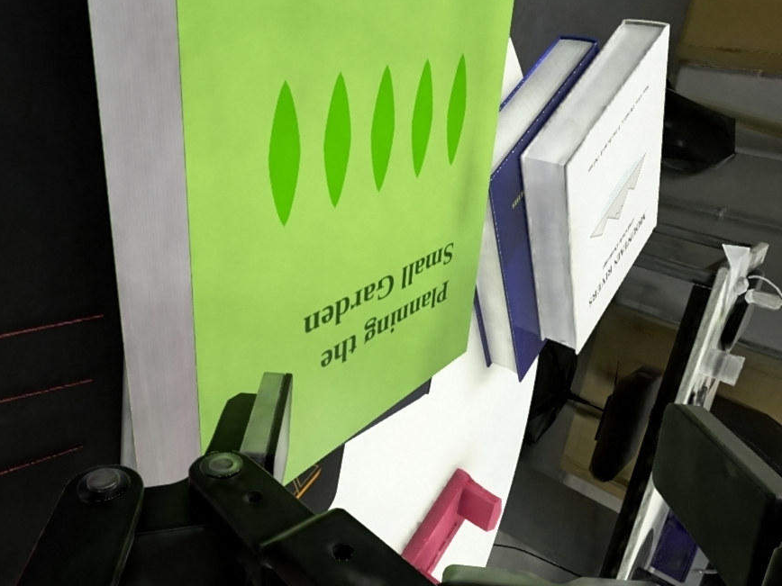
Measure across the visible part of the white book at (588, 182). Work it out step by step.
Physical size ≈ 26.5 cm
Edges: (577, 353), (597, 54)
Size in pixels = √((597 − 577)² + (353 − 54)²) = 300 px
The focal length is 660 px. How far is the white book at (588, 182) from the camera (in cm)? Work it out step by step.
Distance = focal length × physical size / size in pixels = 660 × 26.5 / 300 = 58.3 cm
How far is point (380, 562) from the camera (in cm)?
8.2
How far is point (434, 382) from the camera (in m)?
0.568
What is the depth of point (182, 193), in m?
0.185
